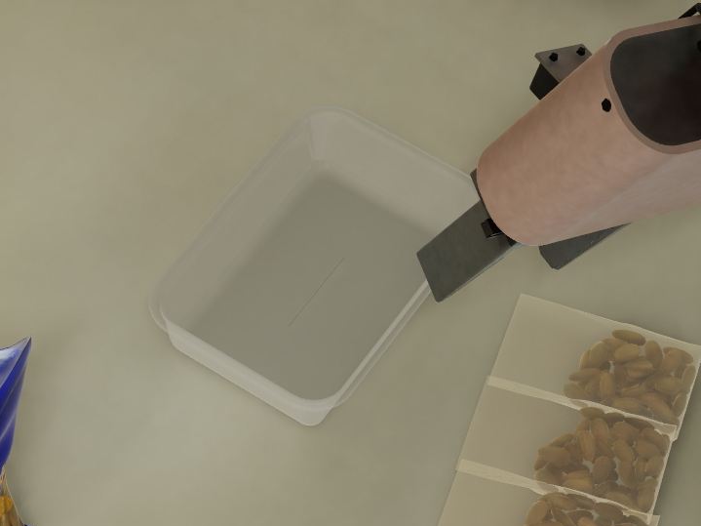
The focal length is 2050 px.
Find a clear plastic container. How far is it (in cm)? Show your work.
Position in the image: (275, 264)
Endpoints: (231, 191), (404, 325)
Apparent span = √((404 − 231)² + (325 − 191)²) = 219 px
Physical span ≈ 11.7 cm
Depth = focal length × physical span ÷ apparent span = 2050 × 11.7 ÷ 219 = 109.5 cm
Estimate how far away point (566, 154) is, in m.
0.798
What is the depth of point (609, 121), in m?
0.773
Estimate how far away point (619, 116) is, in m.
0.768
